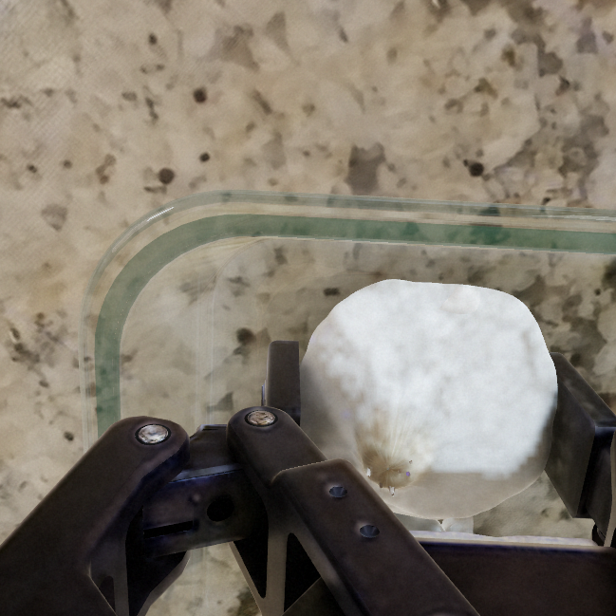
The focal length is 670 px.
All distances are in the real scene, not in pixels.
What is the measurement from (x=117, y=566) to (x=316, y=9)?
129 millimetres

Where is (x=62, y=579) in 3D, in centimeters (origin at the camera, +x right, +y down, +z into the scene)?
(-2.9, 3.2, 8.0)

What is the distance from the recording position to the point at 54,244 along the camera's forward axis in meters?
0.178

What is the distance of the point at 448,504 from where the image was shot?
0.142 m

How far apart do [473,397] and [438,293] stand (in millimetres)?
24

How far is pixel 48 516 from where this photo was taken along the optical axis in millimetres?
91

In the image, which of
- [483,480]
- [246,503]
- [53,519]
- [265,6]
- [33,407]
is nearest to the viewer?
[53,519]

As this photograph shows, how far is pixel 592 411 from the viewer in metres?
0.133

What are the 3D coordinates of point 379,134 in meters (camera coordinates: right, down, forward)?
(0.018, -0.044, 0.170)

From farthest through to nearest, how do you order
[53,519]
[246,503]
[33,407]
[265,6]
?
[33,407], [265,6], [246,503], [53,519]

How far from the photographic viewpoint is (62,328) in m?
0.186

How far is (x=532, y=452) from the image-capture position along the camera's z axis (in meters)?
0.142

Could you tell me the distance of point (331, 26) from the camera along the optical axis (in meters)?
0.161

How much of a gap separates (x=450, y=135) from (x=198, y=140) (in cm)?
6.4

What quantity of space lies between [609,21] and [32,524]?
0.538ft

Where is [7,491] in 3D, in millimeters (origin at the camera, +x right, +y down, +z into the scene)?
(-91, 55, 202)

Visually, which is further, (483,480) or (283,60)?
(283,60)

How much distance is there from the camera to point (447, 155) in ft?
0.564

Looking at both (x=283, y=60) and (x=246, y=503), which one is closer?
(x=246, y=503)

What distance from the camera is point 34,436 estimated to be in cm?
19.6

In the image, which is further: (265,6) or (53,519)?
(265,6)

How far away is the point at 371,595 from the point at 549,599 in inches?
0.99

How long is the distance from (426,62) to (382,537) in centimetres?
12.2
